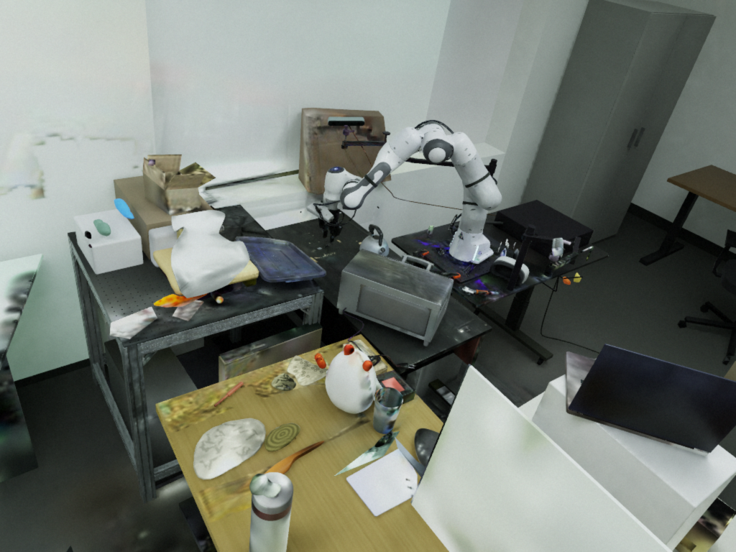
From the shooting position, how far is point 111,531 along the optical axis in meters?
2.106

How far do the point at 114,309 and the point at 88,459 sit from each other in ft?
2.793

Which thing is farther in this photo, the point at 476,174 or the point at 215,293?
the point at 476,174

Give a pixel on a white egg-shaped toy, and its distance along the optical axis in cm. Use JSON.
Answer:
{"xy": [343, 381], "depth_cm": 166.3}

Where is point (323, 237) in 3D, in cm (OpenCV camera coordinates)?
(-20.4, -17.8, 256.6)

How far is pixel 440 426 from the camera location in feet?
5.763

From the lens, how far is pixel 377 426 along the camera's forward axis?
168.6 cm

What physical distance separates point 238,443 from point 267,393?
0.711 feet

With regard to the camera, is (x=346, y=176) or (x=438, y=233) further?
(x=438, y=233)

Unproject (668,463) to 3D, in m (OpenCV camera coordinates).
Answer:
(0.747, 0.466, 1.382)

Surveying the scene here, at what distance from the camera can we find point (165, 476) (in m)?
2.205

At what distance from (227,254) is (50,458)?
119.5 cm

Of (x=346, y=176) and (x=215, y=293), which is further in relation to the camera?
(x=346, y=176)

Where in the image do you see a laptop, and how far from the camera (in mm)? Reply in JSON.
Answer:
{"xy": [625, 379], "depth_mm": 1345}

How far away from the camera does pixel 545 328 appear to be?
359.1 cm

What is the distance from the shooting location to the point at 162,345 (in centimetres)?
185.7

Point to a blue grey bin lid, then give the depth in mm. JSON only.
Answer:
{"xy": [279, 257], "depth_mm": 2236}

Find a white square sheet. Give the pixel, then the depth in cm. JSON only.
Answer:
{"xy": [385, 486], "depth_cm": 154.0}

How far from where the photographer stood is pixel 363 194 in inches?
90.25

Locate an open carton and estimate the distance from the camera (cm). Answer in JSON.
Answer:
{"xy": [177, 187], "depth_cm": 213.5}

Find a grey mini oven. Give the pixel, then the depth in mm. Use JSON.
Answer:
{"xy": [396, 291], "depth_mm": 2018}

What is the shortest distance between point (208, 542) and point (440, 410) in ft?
4.213

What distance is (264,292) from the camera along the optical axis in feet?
6.892
